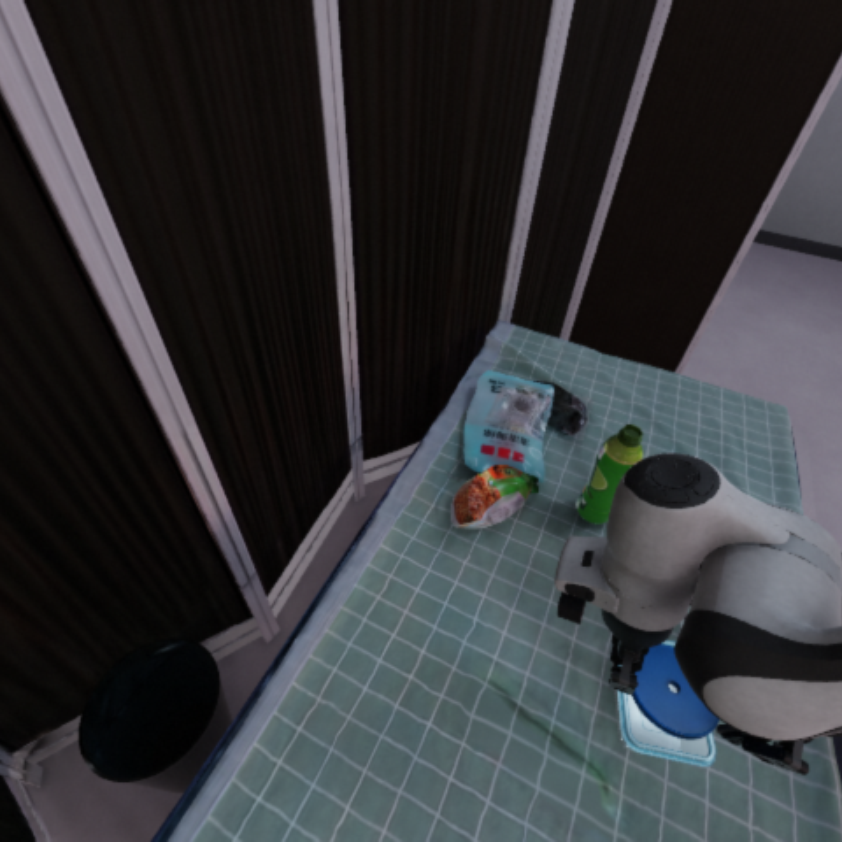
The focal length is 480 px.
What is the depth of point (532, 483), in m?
0.875
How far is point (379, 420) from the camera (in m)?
1.485
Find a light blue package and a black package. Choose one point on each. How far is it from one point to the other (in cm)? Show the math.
Light blue package: pixel (490, 428), depth ~ 97.3 cm
Black package: pixel (565, 406), depth ~ 103.2 cm
Gap across the image ~ 17.7 cm
Depth gap = 103.2 - 97.3 = 5.9 cm
Total distance = sqrt(gap across the image**2 + depth gap**2) = sqrt(17.7**2 + 5.9**2) = 18.7 cm
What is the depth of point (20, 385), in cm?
59.0
